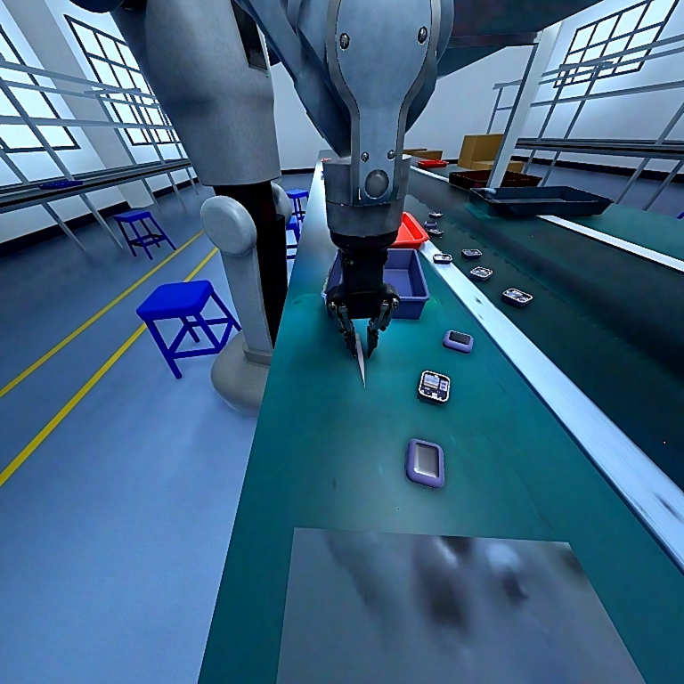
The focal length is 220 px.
camera-nearest of the blue stool at x=162, y=305 and the purple watch case at x=464, y=343 = The purple watch case.
lens-to-spot at x=465, y=52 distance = 94.7 centimetres.
measured depth of the spot at x=468, y=632 = 16.0 centimetres.
depth of the spot at x=524, y=532 = 20.0 centimetres.
proximity winner the spot at x=606, y=369 vs the spot at x=444, y=259 = The spot at x=606, y=369.
closer to viewer the spot at x=21, y=616 vs the spot at x=455, y=428 = The spot at x=455, y=428.
estimated 3D distance, the purple watch case at x=464, y=343 to the spot at x=606, y=369 = 19.9 centimetres.
